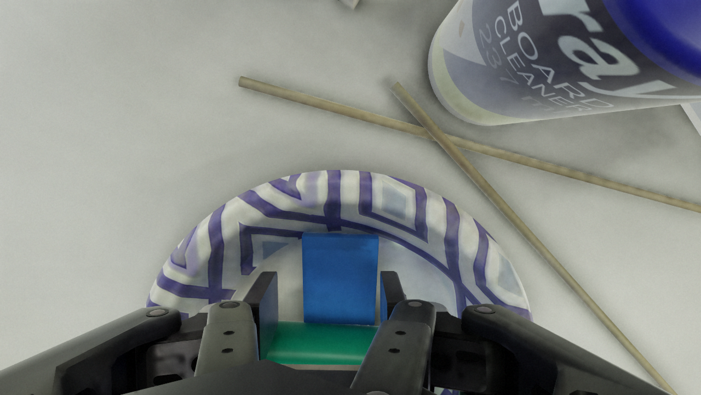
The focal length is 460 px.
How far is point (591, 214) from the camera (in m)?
0.20
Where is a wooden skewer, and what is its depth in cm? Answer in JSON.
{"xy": [510, 213], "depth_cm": 19.2}
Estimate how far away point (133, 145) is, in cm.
19.8
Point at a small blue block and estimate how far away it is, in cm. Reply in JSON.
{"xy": [325, 294], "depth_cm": 18.5}
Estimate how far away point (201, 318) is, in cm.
13.4
